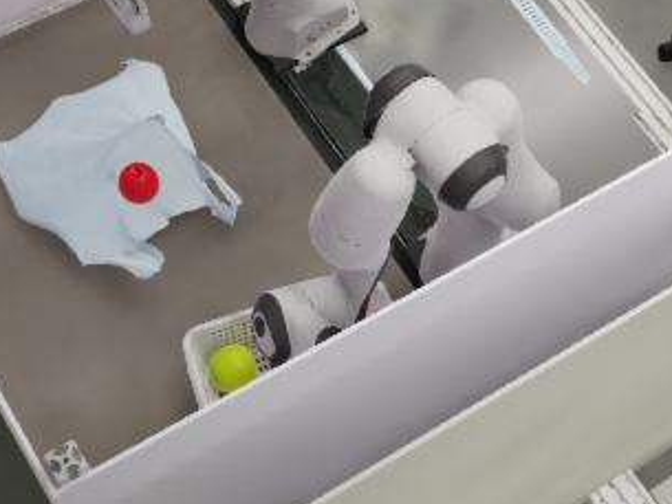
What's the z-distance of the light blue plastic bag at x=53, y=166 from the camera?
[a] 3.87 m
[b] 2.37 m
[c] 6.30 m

b

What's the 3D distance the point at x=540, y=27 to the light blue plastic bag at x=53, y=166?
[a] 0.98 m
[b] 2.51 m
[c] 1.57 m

a

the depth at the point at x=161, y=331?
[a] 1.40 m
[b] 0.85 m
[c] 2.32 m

c

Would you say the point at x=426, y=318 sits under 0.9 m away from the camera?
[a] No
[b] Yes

a

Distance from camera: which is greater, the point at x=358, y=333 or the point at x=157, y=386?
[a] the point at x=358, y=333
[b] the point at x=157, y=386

b

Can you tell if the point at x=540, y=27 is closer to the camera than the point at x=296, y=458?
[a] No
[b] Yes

a

